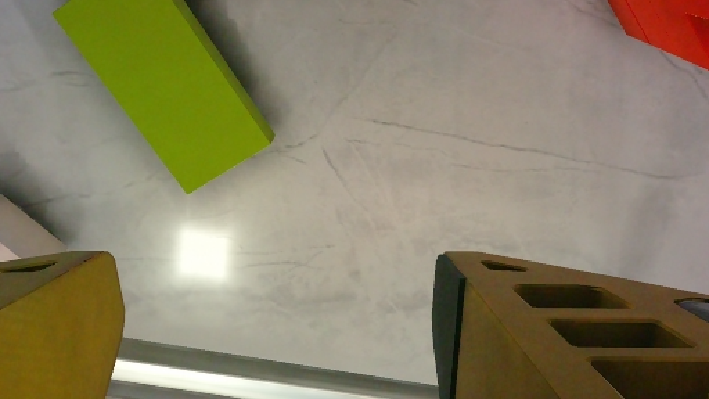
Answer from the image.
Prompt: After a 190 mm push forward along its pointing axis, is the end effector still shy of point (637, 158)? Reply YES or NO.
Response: NO.

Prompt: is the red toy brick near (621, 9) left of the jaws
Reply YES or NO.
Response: NO.

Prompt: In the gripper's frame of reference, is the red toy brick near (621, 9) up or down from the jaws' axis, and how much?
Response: Up 18 mm.

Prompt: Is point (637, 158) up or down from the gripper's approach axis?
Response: Down.

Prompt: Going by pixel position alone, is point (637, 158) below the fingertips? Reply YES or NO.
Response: NO.

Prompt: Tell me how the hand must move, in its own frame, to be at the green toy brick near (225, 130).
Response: Left 27 mm, then down 17 mm, then forward 101 mm.

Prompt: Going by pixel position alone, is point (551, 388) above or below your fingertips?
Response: Below.

